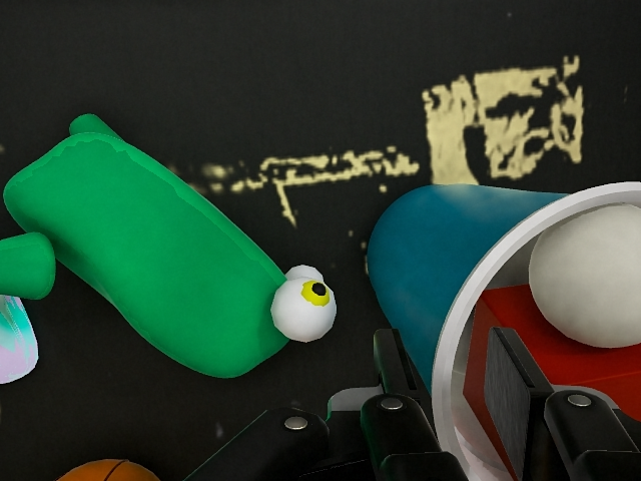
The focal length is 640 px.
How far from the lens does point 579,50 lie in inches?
11.11

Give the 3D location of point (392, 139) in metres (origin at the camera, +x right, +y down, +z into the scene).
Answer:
(0.030, -0.043, 0.273)

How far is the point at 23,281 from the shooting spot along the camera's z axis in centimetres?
19.7

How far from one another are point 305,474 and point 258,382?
0.175m

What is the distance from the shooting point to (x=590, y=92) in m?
0.288

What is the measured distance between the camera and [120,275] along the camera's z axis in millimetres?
209

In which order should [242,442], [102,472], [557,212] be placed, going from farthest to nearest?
1. [102,472]
2. [557,212]
3. [242,442]

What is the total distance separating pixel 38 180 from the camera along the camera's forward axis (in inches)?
7.86

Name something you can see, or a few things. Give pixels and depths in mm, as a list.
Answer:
- green toy creature (144, 264): 209 mm

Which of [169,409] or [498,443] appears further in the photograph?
[169,409]

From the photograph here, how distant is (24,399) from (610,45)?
11.54 inches

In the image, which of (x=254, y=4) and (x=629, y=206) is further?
(x=254, y=4)

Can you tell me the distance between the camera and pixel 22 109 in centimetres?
23.8

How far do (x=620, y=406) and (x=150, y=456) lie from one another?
197 mm

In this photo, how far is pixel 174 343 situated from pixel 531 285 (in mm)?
116

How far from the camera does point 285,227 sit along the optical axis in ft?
0.891

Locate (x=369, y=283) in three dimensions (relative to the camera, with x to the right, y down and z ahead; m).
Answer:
(0.022, 0.019, 0.286)

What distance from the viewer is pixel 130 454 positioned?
0.280 meters
